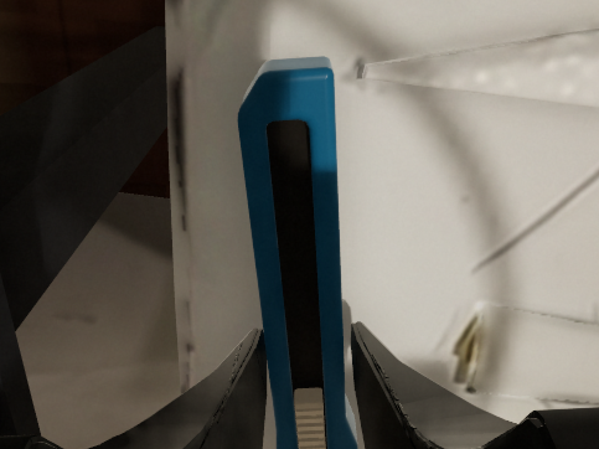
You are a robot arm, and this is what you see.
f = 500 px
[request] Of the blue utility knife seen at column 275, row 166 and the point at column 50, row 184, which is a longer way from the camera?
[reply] The point at column 50, row 184.
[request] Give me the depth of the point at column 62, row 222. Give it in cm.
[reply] 24.4 cm.
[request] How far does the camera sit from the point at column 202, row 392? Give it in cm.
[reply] 9.5 cm.
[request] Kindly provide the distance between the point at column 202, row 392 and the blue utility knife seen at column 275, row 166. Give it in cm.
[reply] 4.9 cm.
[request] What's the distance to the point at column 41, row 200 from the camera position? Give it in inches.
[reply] 8.7 in.
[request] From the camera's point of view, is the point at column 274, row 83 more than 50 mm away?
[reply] Yes.
